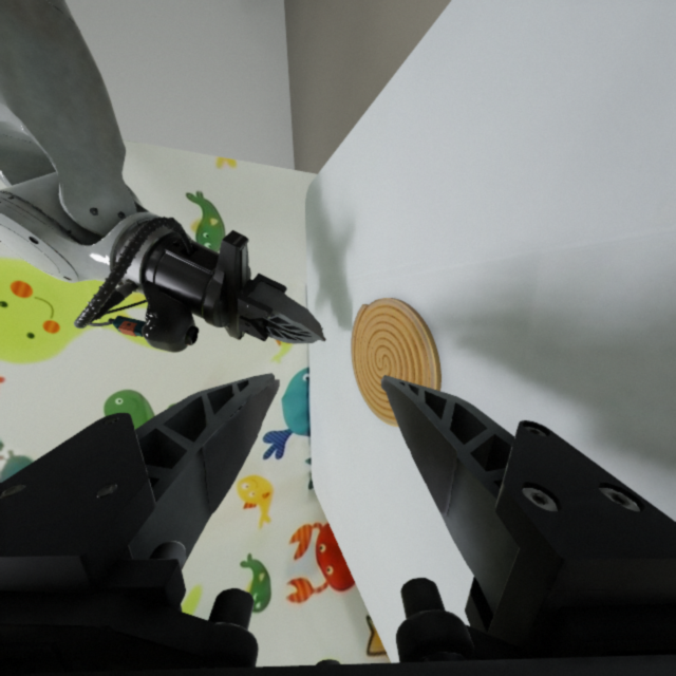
Does the end effector need a leftward or rightward shift to align with pixel (317,326)?
Answer: left
Please estimate the fingertips' distance from pixel (146,290).
Answer: 192 mm
which direction should the robot hand go, and how much, to face pixel (31,117) straight on
Answer: 214 mm left, 162 mm up
